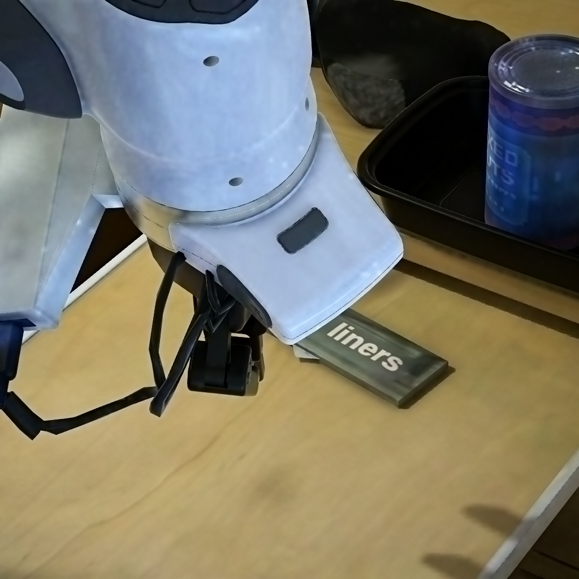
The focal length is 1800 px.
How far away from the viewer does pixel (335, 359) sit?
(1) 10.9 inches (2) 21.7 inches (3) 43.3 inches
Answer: 3
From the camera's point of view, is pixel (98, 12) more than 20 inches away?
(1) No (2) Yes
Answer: 2
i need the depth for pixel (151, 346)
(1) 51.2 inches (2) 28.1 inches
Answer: 2
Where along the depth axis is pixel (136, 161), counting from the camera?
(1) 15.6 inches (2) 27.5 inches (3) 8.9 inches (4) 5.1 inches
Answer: 2
